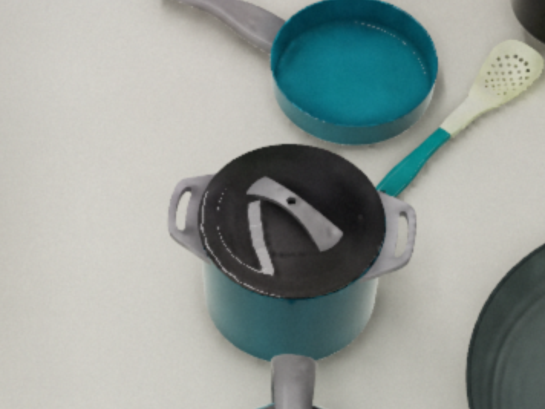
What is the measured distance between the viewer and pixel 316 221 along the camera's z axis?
1225 millimetres

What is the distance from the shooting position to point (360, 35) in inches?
56.48

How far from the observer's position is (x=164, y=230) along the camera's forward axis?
1340 millimetres

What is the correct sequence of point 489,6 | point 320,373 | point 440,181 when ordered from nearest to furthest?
point 320,373
point 440,181
point 489,6

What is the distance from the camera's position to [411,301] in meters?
1.312

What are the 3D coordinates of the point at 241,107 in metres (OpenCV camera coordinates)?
(-0.021, -0.065, 1.399)

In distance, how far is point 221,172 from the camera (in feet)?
4.134

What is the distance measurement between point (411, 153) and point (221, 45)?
161 millimetres

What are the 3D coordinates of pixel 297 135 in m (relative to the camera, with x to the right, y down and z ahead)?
(0.017, -0.046, 1.386)

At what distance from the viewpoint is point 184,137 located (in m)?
1.384

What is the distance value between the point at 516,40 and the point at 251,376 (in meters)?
0.318

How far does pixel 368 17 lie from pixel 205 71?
120mm

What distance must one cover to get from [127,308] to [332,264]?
15.5 centimetres

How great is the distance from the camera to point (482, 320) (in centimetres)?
126.2

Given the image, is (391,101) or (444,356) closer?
(444,356)

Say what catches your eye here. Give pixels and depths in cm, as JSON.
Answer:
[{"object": "skimmer", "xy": [456, 121], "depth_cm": 138.4}, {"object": "teal frying pan", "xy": [381, 52], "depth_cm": 142.6}, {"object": "dark pot lid", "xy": [280, 215], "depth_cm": 123.3}, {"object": "teal pot", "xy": [342, 322], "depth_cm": 125.4}]

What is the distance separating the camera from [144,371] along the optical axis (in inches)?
50.34

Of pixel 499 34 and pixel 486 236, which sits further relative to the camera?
pixel 499 34
